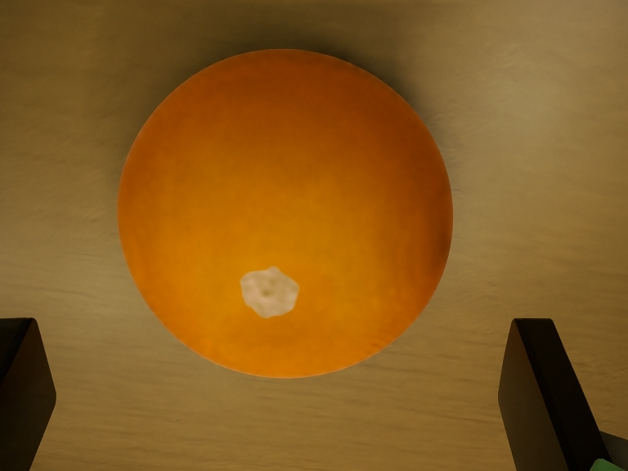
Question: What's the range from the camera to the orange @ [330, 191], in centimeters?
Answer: Roughly 13.6cm from the viewpoint.

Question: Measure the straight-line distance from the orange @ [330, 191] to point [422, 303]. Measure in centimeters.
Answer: Best guess: 3.8cm.

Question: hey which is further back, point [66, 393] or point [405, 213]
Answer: Point [66, 393], it's more distant.

